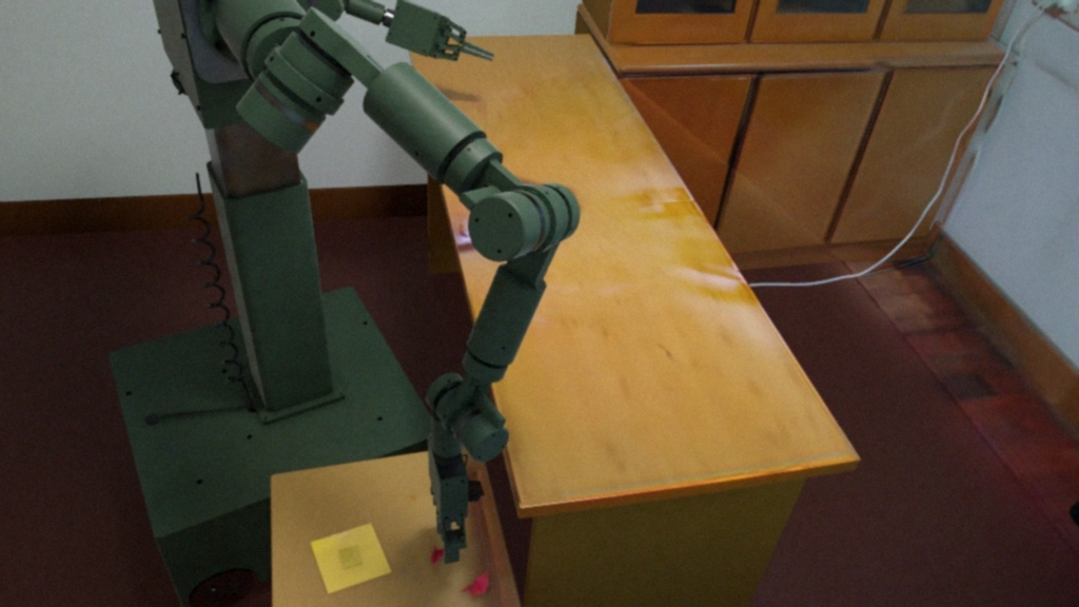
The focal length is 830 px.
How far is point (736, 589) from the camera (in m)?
1.485
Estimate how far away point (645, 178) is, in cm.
174.0
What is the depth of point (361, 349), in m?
1.922
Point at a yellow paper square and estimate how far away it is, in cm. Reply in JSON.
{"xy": [324, 555], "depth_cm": 132.1}
